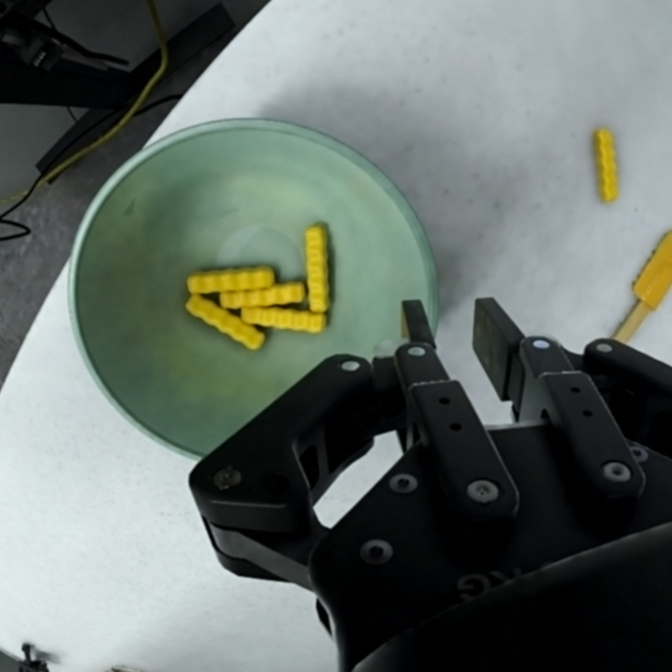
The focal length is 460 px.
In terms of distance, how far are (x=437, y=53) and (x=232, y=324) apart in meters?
0.20

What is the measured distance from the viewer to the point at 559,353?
0.12 metres

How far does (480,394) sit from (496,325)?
20.1 centimetres

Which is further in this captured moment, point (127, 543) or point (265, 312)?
point (127, 543)

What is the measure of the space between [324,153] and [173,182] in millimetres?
77

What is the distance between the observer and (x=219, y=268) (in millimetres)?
263

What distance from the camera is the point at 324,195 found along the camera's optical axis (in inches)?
9.15

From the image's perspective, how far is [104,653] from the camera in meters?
0.47

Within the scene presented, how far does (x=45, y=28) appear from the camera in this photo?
0.26 metres

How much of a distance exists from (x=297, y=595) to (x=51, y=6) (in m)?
1.37

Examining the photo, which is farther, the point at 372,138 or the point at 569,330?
the point at 569,330

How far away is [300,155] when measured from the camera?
7.52 inches

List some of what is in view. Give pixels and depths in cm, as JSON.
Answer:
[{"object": "yellow crinkle-cut stick", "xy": [248, 333], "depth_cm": 26.5}]

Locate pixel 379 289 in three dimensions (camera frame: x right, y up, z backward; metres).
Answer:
(0.023, 0.024, -0.241)

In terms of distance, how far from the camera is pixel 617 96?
24.0 cm

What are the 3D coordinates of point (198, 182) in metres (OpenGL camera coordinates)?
(-0.071, 0.077, -0.219)

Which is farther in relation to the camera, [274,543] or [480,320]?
[480,320]

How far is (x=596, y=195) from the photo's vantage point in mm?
270
